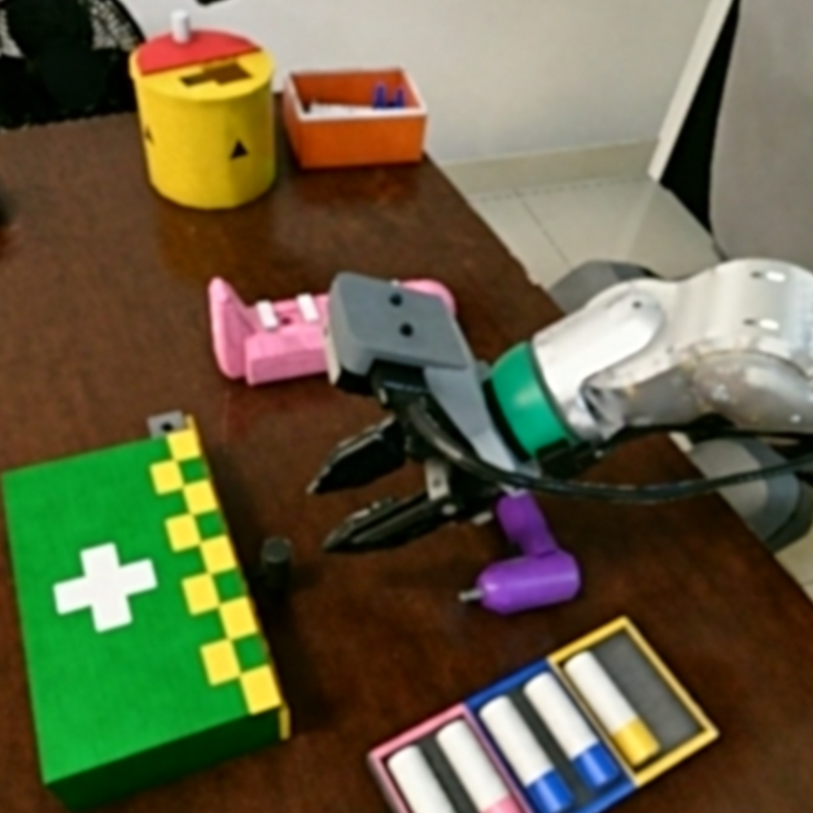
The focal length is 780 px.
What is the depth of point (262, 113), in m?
0.66
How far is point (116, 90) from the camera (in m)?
1.40
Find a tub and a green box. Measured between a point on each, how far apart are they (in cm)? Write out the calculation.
Tub: pixel (383, 143), depth ≈ 74.7 cm
Green box: pixel (156, 648), depth ≈ 38.8 cm
Offset in the image plane ≈ 41.9 cm
Depth offset = 74.7 − 38.8 = 35.9 cm
Distance = √(offset in the image plane² + depth offset²) = √(41.9² + 35.9²) = 55.2 cm
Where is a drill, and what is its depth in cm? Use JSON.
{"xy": [553, 577], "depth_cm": 46.4}
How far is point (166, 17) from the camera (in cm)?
149.7
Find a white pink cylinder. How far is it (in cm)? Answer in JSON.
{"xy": [481, 772], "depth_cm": 39.9}
